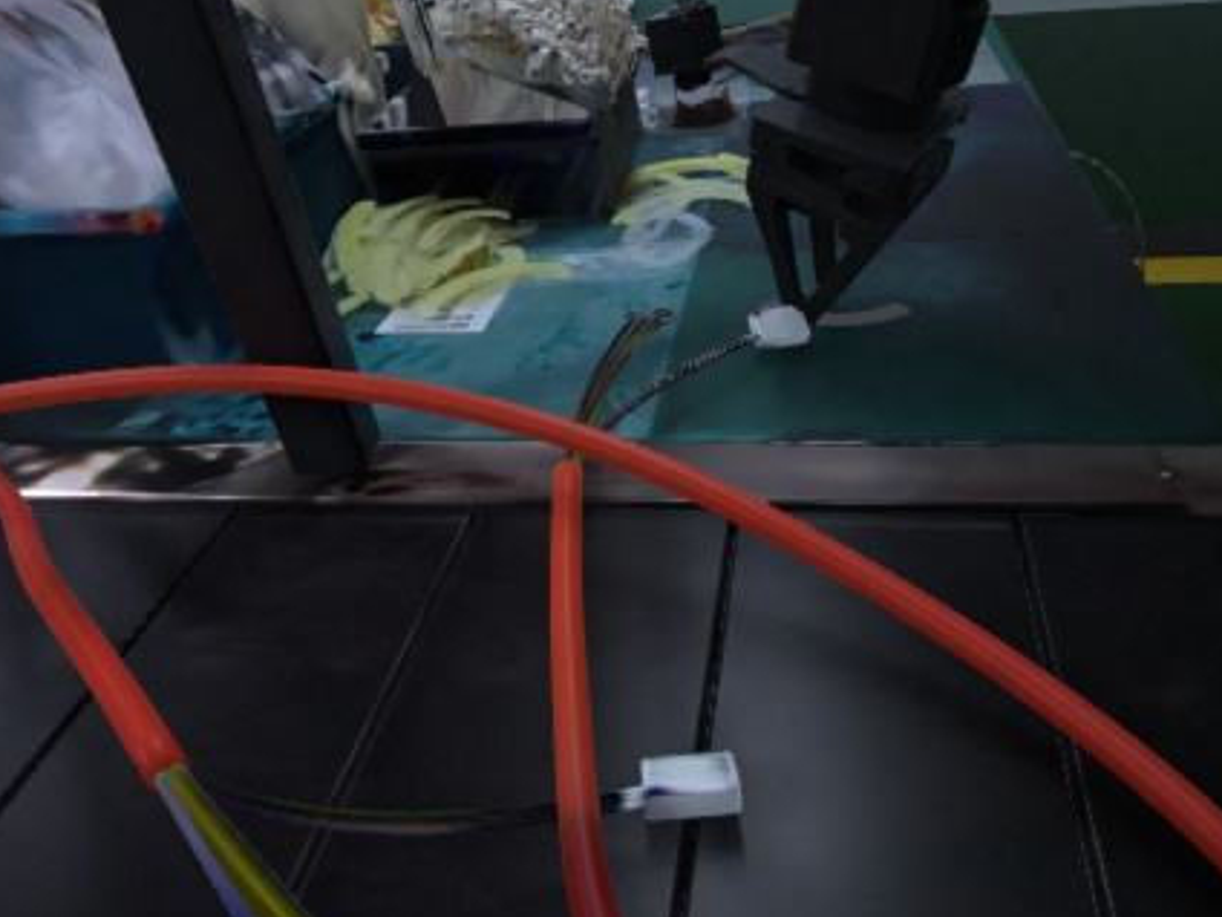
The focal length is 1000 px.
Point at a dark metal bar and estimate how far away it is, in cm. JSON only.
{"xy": [281, 278], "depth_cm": 36.6}
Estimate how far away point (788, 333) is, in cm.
46.1
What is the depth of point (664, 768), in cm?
26.4
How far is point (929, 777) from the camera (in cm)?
27.1
